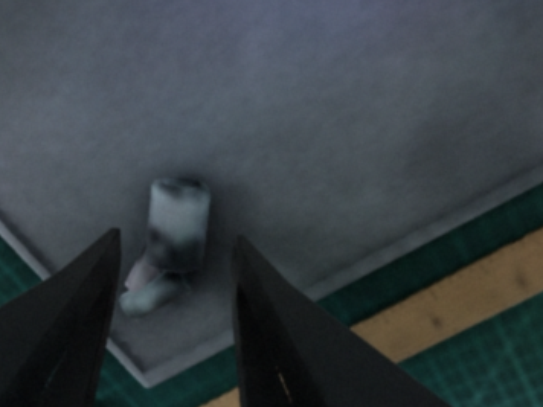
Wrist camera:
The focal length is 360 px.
depth order pixel (371, 342) vs the small twisted scrap at (174, 246) - farther: Pixel (371, 342)
foreground pick, pixel (26, 293) vs pixel (498, 195): Pixel (26, 293)
pixel (336, 176) range from camera: 133 millimetres
closest to lens, pixel (395, 326) or pixel (508, 381): Pixel (395, 326)
3D dist the small twisted scrap at (174, 246) to pixel (498, 195): 112 millimetres
measured distance pixel (508, 381) to pixel (26, 293): 201 millimetres
sensor-to-pixel (63, 326) distance: 61 millimetres
